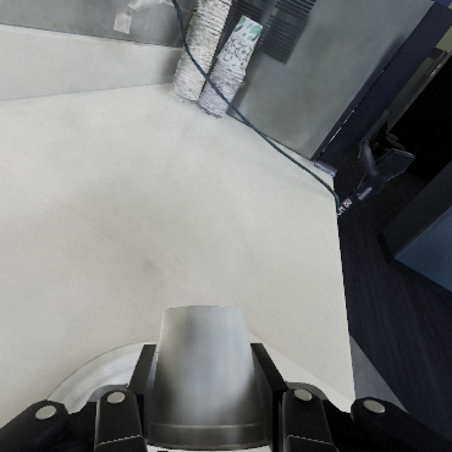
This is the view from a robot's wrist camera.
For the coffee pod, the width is 0.038 m.
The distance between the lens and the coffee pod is 0.109 m.
